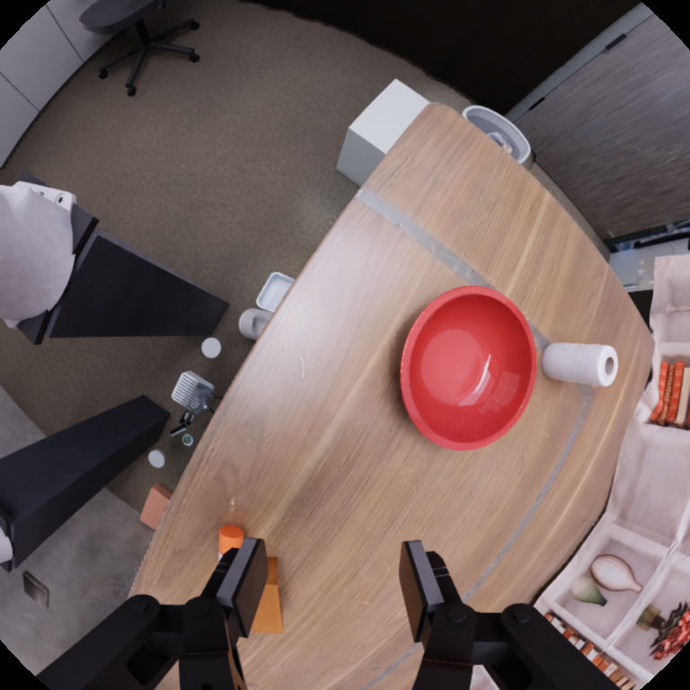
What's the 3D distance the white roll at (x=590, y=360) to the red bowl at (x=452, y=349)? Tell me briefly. Best guess: 0.170 meters.
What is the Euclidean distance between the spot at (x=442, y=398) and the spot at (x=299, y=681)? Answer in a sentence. They're about 0.582 meters apart.
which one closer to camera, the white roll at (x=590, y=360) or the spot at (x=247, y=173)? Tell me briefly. Looks like the white roll at (x=590, y=360).
